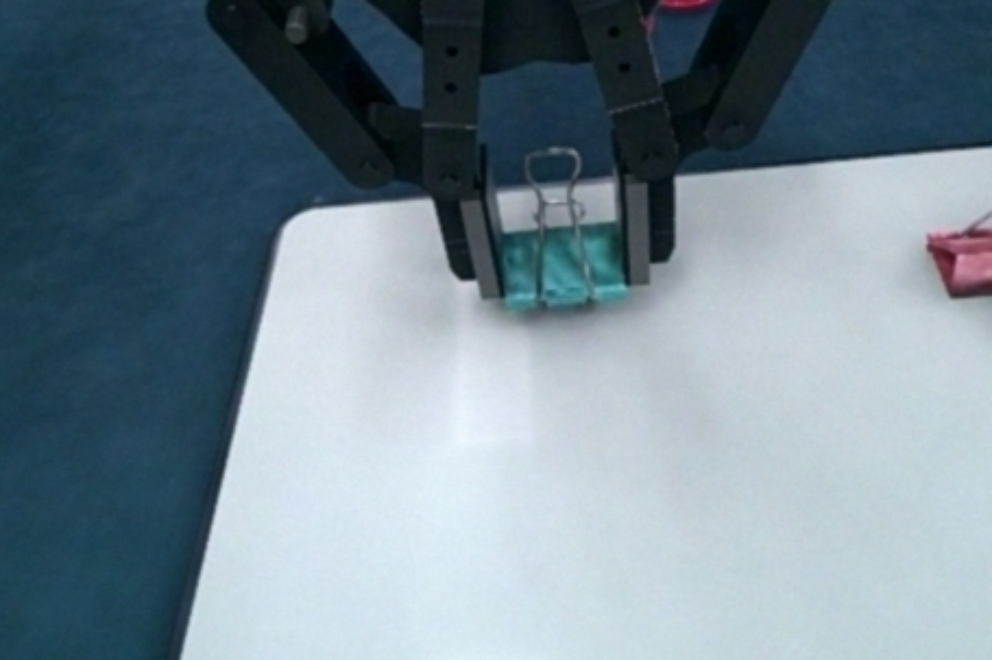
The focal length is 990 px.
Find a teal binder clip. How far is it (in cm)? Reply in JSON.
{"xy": [554, 262], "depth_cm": 26.2}
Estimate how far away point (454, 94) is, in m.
0.209
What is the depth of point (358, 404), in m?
0.257
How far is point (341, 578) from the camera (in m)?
0.220
